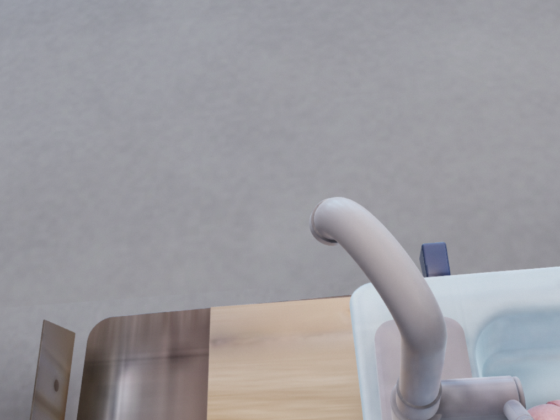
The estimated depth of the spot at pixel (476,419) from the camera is 0.367 metres.
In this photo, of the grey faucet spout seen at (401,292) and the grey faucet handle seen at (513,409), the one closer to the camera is the grey faucet spout.
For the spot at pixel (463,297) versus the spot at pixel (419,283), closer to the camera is the spot at pixel (419,283).
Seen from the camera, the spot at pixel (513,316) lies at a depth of 0.452 metres.
